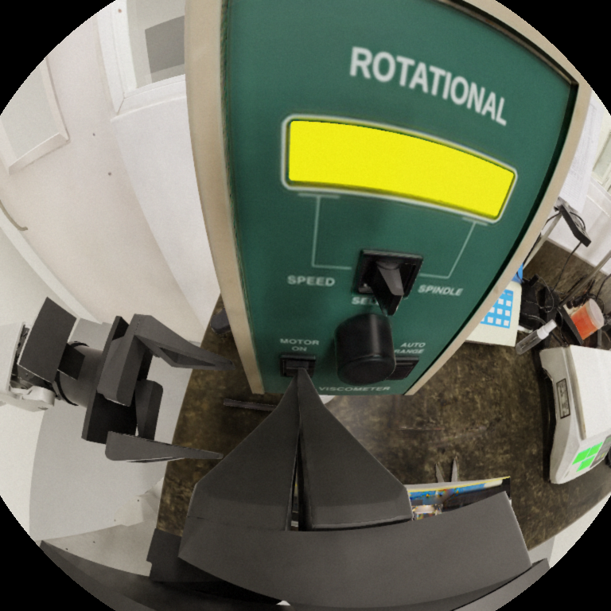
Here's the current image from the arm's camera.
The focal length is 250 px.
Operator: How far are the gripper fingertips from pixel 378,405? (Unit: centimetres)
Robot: 27.4 centimeters
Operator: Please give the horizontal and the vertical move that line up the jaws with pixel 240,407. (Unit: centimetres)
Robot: left by 9.1 centimeters, down by 19.6 centimeters
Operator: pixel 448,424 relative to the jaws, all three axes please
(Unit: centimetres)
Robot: right by 22.7 centimeters, down by 22.9 centimeters, forward by 11.3 centimeters
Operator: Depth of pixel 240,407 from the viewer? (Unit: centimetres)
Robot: 32.5 centimeters
